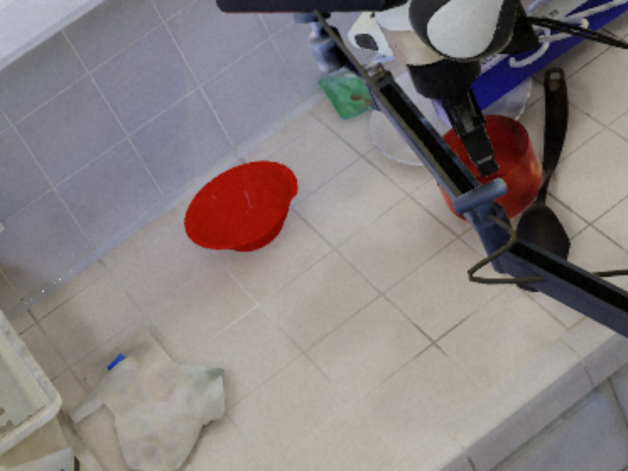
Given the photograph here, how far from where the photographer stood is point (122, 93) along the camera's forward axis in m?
2.120

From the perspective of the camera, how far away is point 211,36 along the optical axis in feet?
7.033

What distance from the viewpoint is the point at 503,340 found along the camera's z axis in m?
1.845

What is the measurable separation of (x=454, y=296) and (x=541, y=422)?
0.191 metres

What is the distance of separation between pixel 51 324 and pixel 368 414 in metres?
0.499

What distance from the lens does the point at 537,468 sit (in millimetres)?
1851

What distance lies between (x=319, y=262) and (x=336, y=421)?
0.251 meters

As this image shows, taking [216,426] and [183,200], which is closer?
[216,426]

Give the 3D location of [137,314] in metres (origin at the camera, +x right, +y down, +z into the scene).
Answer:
(-0.215, 0.097, 2.102)

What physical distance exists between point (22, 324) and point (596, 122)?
758 mm

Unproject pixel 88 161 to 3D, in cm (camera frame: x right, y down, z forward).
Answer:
(-28.1, -9.3, 214.3)

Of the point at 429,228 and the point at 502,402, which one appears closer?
the point at 502,402

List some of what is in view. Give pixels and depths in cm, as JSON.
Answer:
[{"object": "red bowl", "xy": [227, 210], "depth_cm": 215.1}, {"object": "white bag", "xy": [173, 409], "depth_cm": 196.0}]

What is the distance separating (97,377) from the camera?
6.710 ft

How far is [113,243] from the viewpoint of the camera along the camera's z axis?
7.263 ft

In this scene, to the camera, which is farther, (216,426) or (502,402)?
(216,426)

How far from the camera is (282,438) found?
1.869 m

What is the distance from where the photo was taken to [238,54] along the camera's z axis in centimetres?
217.6
